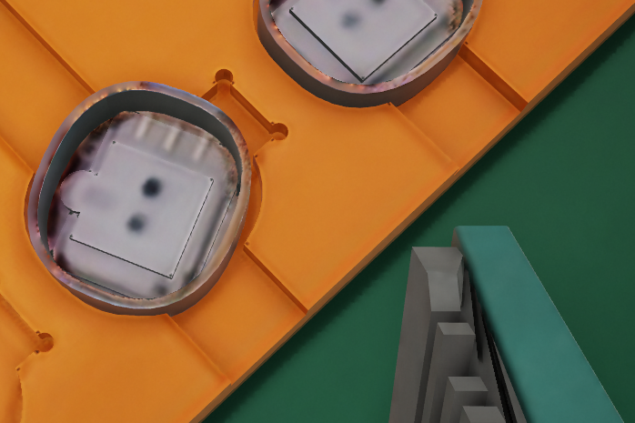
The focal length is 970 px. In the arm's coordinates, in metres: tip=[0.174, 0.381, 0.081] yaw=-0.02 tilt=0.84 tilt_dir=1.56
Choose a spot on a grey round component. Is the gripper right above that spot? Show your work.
Grey round component: pixel (129, 216)
Spot straight below the gripper: (187, 404)
Offset right in the picture ≈ -0.007 m
Offset up in the picture ≈ 0.024 m
Picture right, in the arm's axes = (cos(yaw), sin(yaw)) = (cos(-0.02), sin(-0.02)) = (1.000, -0.020)
Picture up, in the arm's axes = (-sin(yaw), cos(yaw)) = (0.020, 1.000)
Move = offset right · picture right + offset up · picture up = -0.007 · (1.000, -0.020) + 0.024 · (0.020, 1.000) = (-0.007, 0.024) m
New position = tip + move = (0.174, 0.381) + (-0.007, 0.024) = (0.167, 0.405) m
Distance to move = √((-0.007)² + 0.024²) = 0.025 m
Lined up (within 0.02 m)? 0.025 ≥ 0.02, so no
